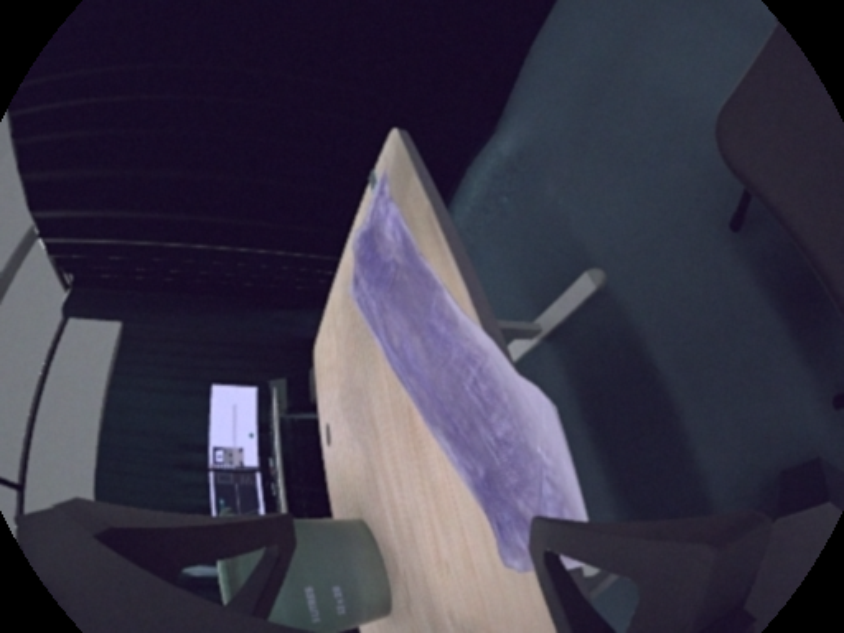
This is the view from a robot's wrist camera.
**Question:** How far ahead, along the approach direction, is the thin purple sheet at column 459, row 409 from the gripper fingers, in mm?
**Answer:** 94

**Question:** Need to know: does aligning with the thin purple sheet at column 459, row 409 require a leftward move of the jaws? (yes/no)
**Answer:** no

**Question:** The thin purple sheet at column 459, row 409 relative to the end effector axis, up/down, as seen from the wrist camera, in mm? Use signs: + is up.
**Answer:** 31

